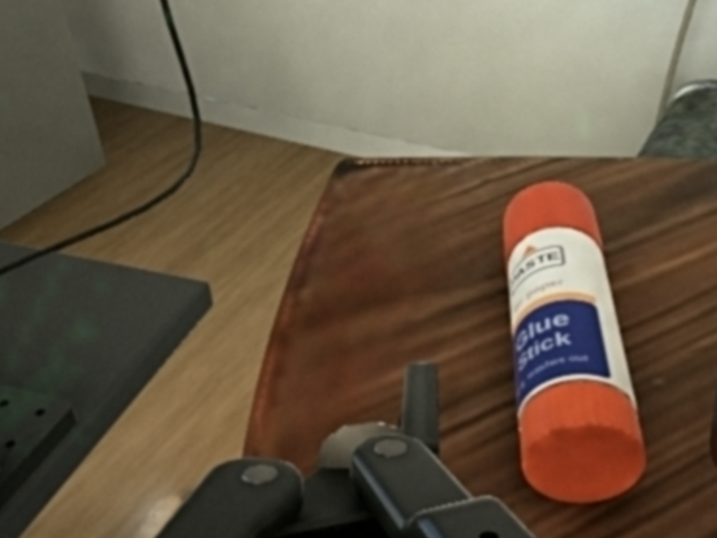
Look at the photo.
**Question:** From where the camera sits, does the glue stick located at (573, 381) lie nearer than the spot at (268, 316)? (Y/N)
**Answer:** Y

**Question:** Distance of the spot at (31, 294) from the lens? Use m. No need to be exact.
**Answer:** Roughly 0.60 m

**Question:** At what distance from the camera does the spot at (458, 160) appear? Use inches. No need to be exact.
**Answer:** Roughly 12 in

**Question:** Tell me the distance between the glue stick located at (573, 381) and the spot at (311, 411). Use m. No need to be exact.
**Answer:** Roughly 0.07 m

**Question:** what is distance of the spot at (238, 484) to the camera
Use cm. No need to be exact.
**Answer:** Roughly 11 cm

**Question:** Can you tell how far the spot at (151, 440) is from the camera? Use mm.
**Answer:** Roughly 1582 mm

